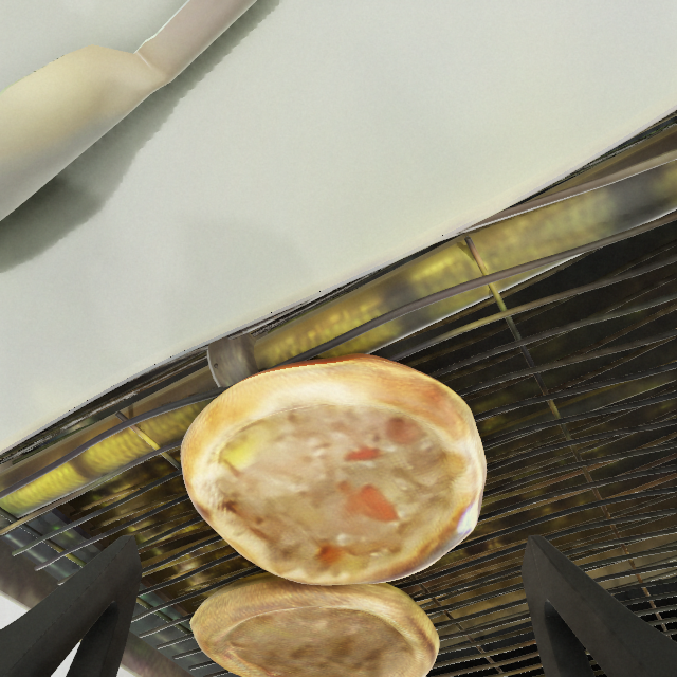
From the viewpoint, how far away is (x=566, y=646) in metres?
0.12

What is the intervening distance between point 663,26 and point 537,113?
2.8 cm

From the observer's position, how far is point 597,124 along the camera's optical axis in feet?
0.38

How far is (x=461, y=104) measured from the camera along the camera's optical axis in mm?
114

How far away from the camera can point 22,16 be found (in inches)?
4.51

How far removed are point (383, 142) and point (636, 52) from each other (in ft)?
0.18

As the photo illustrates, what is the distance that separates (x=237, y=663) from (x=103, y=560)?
173 mm

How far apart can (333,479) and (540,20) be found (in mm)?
141

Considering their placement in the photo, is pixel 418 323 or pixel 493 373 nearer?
pixel 418 323

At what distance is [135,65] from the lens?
10.1cm

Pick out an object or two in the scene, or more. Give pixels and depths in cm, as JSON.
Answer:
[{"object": "round meat pastry", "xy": [363, 483], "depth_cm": 18.2}]

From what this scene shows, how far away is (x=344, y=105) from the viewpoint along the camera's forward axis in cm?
11.6

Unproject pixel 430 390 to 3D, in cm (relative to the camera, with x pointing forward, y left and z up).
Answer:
(15.6, -2.7, -1.6)

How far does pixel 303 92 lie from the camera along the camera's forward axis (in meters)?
0.12

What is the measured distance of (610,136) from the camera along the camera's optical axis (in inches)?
4.56

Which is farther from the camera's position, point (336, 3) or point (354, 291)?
point (354, 291)

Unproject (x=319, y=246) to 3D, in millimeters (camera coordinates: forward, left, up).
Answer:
(132, 5, 23)

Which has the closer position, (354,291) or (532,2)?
(532,2)
